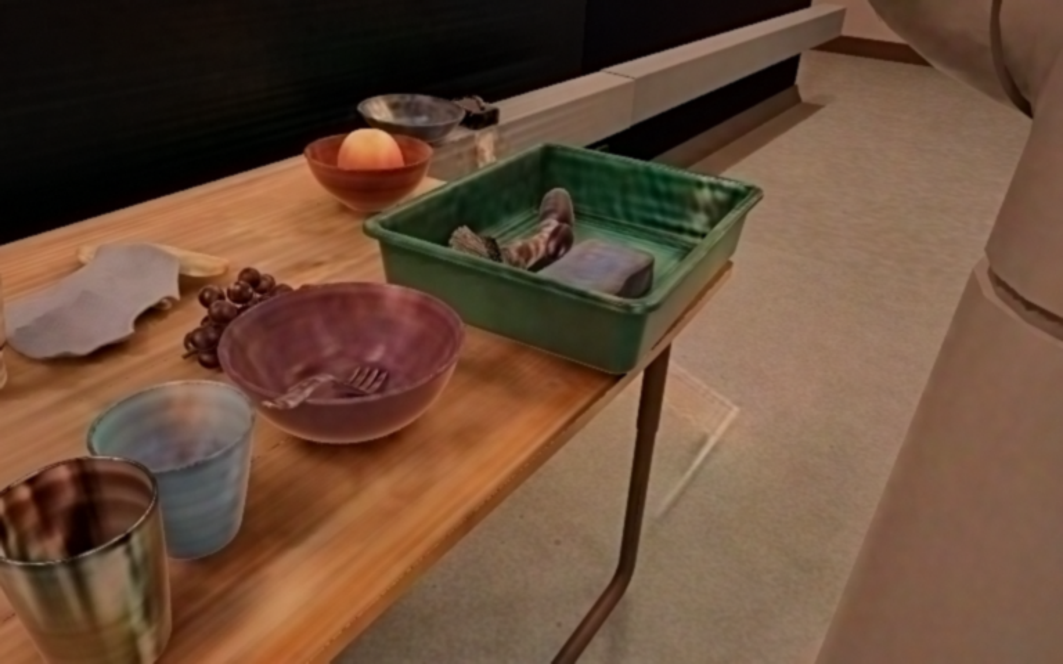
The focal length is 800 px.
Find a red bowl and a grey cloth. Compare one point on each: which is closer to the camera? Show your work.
Red bowl: pixel (397, 180), depth ≈ 85.9 cm
Grey cloth: pixel (79, 306), depth ≈ 65.2 cm
Compare the depths: 65.2 < 85.9
Closer: grey cloth
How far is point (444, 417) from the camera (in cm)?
56.9
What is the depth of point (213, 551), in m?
0.443
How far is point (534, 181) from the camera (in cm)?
91.3
